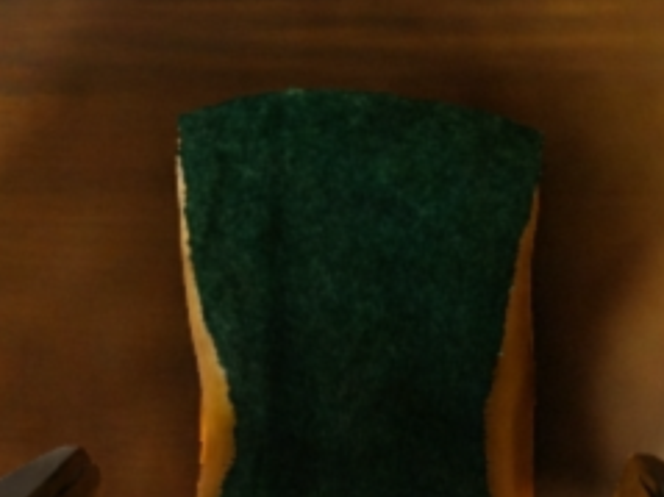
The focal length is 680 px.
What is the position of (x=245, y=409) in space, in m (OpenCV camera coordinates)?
(-0.012, 0.021, 0.088)

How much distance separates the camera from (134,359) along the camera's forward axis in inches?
4.52

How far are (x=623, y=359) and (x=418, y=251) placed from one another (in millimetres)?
48

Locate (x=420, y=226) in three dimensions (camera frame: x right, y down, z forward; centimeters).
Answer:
(1.1, -0.3, 8.7)

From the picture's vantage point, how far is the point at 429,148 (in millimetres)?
89

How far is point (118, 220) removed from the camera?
0.121m

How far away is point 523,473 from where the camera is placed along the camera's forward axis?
0.104m

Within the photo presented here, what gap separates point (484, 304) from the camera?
8.7cm

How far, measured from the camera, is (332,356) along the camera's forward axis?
87 millimetres

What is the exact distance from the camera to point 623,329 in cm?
10.9

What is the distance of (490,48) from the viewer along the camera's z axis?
0.124 metres

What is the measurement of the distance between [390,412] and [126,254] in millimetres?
59

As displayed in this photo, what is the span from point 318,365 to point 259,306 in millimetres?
11

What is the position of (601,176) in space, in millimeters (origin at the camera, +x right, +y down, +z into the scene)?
(49, -13, 116)

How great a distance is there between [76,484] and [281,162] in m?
0.051

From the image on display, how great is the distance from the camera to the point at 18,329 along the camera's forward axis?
0.386ft
